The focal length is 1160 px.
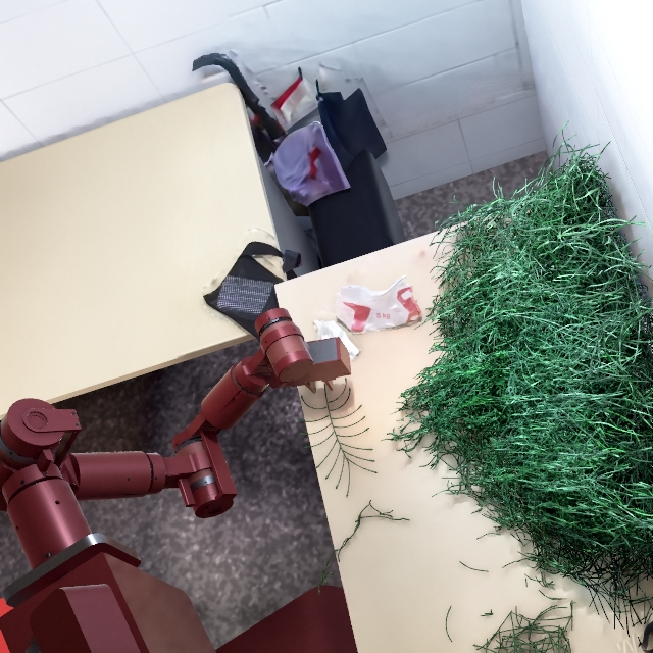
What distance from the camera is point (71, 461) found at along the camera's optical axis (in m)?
1.776

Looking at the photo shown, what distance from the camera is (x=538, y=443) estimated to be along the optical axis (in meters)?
1.782

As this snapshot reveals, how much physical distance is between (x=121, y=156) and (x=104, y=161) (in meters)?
0.040

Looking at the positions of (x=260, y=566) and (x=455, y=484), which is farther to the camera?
(x=260, y=566)

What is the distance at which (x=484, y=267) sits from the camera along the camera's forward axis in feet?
6.681

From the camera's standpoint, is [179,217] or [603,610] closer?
[603,610]

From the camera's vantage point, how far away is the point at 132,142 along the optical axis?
2.487 meters

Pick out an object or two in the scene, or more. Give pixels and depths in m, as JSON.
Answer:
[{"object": "tangled green sprig", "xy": [539, 465], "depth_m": 1.723}, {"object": "black bag", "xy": [250, 279], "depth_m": 2.247}]

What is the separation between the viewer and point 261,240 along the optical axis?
2308 mm

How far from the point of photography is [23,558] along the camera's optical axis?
2.994 meters

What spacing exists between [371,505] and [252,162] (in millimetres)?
793

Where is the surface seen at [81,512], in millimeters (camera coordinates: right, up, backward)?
(-343, -260, -1620)

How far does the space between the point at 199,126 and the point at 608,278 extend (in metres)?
1.031

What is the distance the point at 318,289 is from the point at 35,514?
0.775 m

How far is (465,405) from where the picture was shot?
1849 millimetres

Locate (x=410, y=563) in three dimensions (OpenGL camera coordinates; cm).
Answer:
(14.0, -39.5, -192.8)

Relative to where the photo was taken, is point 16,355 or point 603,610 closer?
point 603,610

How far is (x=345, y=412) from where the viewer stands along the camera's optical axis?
6.765 feet
